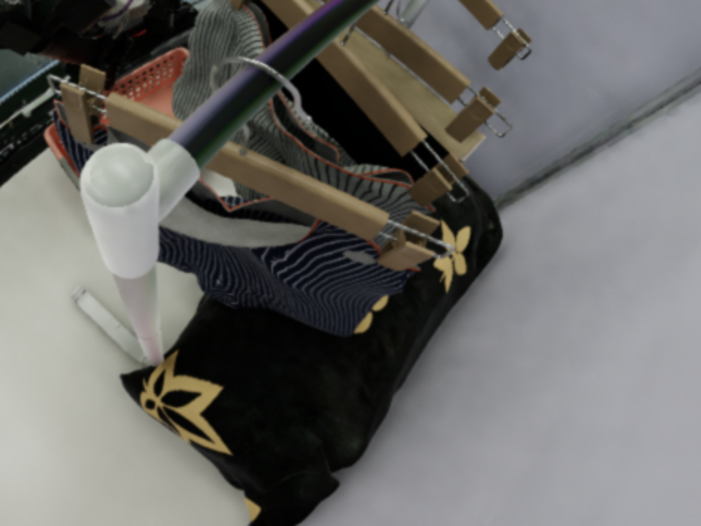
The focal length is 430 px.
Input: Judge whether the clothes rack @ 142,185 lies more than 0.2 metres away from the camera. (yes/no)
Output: No
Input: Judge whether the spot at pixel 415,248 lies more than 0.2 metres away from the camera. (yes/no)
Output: Yes
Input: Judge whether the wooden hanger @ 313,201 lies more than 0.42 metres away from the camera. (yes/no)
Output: No
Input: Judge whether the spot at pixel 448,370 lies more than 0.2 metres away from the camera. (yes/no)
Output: Yes
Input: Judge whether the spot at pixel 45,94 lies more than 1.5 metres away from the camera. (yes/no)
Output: No
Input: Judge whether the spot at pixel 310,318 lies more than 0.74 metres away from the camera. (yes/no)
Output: No
